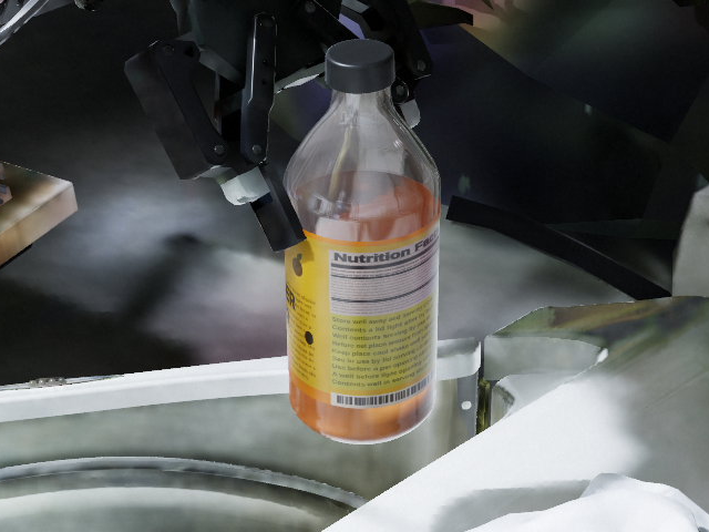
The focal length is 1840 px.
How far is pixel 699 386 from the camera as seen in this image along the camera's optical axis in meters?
1.039

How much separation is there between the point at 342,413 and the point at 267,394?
0.811ft

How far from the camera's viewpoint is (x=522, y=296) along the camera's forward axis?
2775mm

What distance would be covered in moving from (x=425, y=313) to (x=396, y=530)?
0.512ft

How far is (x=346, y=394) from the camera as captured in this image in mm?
833

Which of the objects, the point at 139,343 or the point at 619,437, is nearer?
the point at 619,437

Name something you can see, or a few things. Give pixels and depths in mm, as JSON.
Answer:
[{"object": "vinegar bottle", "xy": [349, 275], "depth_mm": 800}]

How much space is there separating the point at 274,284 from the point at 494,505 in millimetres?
1870

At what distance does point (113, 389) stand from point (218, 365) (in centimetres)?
9.9

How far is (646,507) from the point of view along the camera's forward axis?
2.665 feet

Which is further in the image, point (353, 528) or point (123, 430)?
point (123, 430)

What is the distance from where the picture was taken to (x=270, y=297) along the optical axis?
9.114ft

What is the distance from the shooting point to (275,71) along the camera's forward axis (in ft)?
2.655

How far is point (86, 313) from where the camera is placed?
9.010 ft

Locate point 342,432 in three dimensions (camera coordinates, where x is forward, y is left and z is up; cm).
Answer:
(84.5, 0.5, -7.7)

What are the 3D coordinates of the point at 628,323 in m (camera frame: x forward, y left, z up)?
(1.112, -0.166, -0.034)

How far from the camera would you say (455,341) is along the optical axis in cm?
117.0

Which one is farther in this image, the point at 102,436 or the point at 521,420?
the point at 102,436
